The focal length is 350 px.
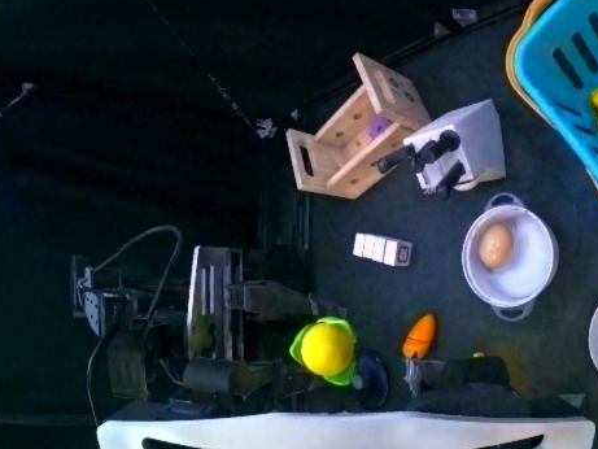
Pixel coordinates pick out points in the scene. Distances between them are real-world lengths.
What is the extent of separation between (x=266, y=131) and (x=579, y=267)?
0.798 m

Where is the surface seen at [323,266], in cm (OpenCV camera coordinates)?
(4.9, 8.5, 70.5)

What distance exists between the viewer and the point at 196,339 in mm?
263

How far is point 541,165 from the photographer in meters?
0.356

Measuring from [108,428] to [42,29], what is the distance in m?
0.683

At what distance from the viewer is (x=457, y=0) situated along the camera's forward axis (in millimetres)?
398

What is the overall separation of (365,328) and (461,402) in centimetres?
53.9

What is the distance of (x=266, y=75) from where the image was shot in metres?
0.676

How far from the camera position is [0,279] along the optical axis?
56.7cm

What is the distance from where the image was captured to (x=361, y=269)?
0.615 m

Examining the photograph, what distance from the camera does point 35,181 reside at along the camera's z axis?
0.608m

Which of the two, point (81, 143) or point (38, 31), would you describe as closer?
point (38, 31)

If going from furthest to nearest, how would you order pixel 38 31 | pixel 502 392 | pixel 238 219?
pixel 238 219 → pixel 38 31 → pixel 502 392

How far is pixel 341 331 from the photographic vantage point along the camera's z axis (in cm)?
23.6

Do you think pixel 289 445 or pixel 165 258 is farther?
pixel 165 258

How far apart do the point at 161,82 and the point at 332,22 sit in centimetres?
41.1

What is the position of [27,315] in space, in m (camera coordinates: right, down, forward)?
(-0.590, 0.197, 0.586)
